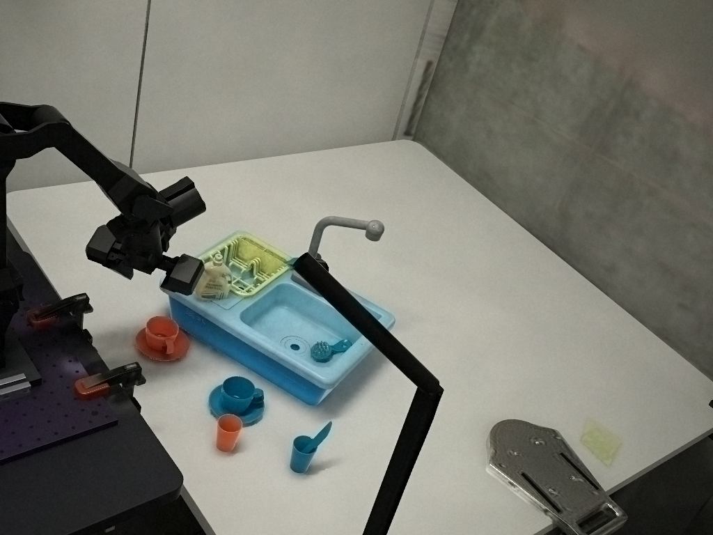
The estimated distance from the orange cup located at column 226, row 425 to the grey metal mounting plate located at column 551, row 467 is 2 ft.
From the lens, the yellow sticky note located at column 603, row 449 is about 5 ft away.
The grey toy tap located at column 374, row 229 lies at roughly 5 ft from the camera.
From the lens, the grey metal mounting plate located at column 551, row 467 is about 5 ft away.
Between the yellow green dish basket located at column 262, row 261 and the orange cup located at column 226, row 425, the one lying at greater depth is the yellow green dish basket.
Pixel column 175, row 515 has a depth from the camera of 7 ft.
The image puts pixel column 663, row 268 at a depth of 7 ft.
